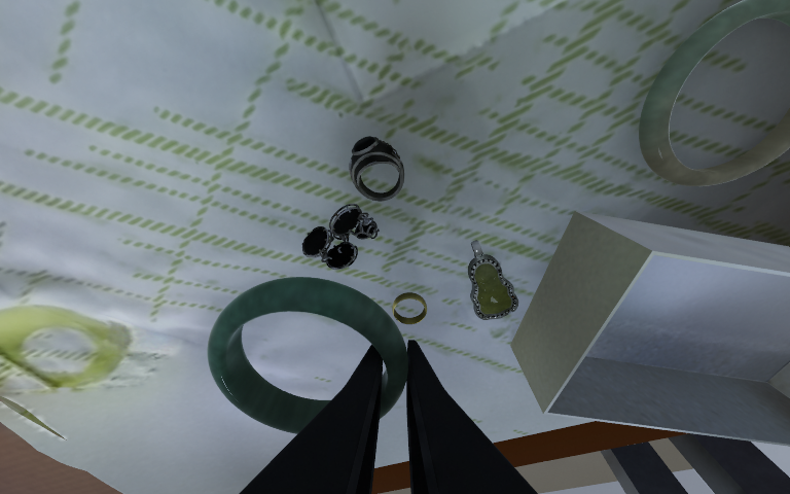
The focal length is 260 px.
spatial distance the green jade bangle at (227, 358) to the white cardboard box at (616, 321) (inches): 8.3
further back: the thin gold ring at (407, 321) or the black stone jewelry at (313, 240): thin gold ring
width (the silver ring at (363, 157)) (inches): 1.0
